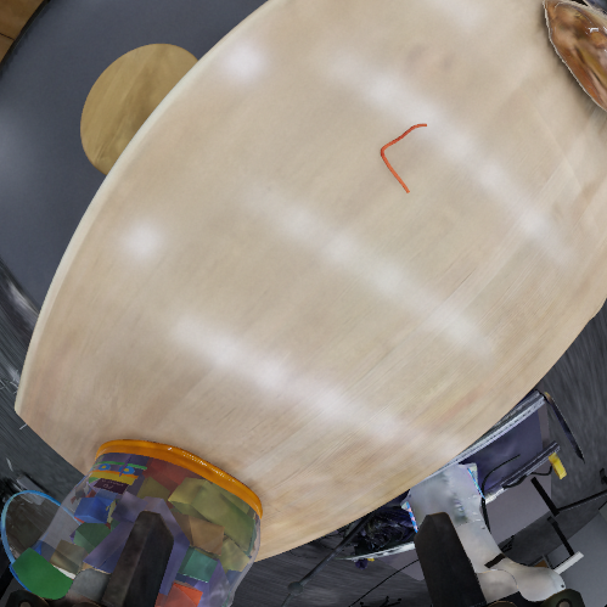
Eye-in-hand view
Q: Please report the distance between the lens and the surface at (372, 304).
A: 299 millimeters
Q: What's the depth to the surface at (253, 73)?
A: 224 millimeters
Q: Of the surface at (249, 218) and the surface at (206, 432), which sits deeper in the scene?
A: The surface at (206, 432)
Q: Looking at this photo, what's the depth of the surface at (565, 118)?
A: 226 millimeters
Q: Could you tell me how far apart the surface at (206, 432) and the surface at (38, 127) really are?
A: 1856 millimeters
